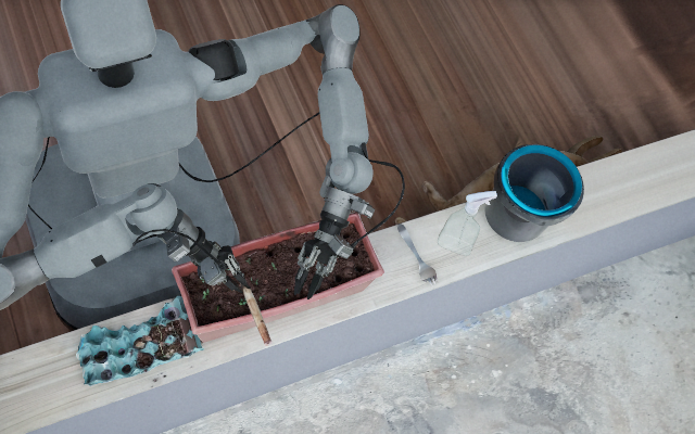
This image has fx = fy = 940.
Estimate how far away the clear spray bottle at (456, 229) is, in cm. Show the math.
Real span ≈ 9.3 cm
Edges: (445, 224), (477, 238)
Span in the image = √((477 − 445)² + (238 − 224)²) = 35 px
Distance from the camera = focal length × real span / span in the image = 940 × 9.3 / 35 = 249.8 cm
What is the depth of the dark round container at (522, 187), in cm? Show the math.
Real span ≈ 28.2 cm
Edges: (486, 216), (574, 162)
Span in the image = √((574 − 486)² + (216 − 162)²) = 103 px
Distance from the camera = focal length × real span / span in the image = 940 × 28.2 / 103 = 257.4 cm
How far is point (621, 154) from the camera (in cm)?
280.3
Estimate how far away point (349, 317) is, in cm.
245.9
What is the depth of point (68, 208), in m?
2.768
